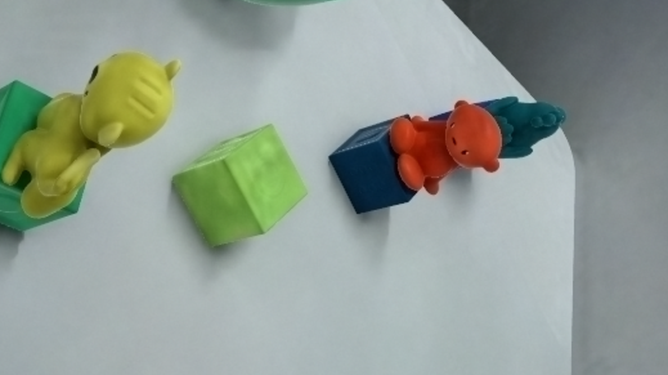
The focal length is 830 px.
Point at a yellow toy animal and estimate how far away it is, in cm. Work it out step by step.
Position in the image: (83, 125)
Edges: (31, 175), (173, 59)
Apparent span = √((173 - 31)² + (175 - 59)²) = 183 px
Actual span ≈ 8.9 cm
Distance = focal length · actual span / apparent span = 830 · 8.9 / 183 = 40.4 cm
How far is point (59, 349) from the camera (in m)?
0.450
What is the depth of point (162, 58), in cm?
56.5
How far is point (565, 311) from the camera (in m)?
0.890
